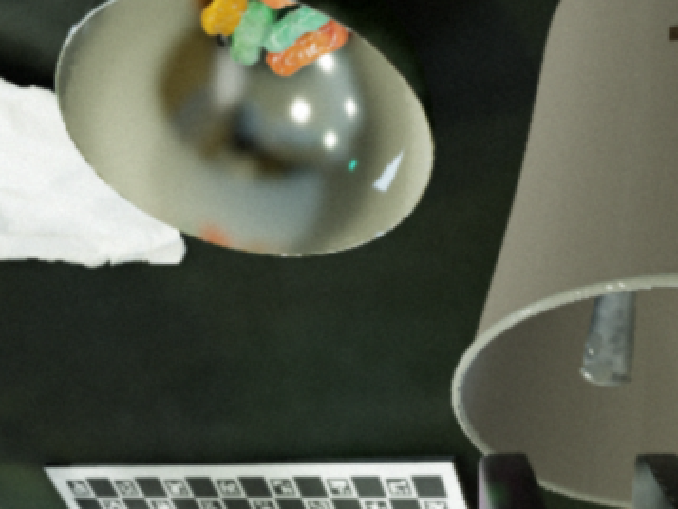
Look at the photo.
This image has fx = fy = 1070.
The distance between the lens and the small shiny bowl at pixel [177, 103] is forty centimetres.
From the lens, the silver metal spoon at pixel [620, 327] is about twenty-eight centimetres away.
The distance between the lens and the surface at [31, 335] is sixty centimetres.
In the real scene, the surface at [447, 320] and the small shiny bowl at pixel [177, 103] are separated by nineteen centimetres, point to point.
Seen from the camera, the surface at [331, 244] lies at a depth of thirty-nine centimetres.
